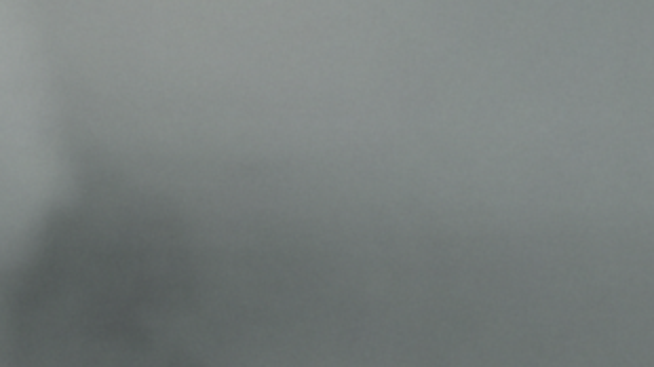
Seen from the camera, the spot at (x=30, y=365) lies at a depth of 106 millimetres.
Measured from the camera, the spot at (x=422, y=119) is 99 millimetres away.
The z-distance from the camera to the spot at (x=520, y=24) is 96 millimetres.
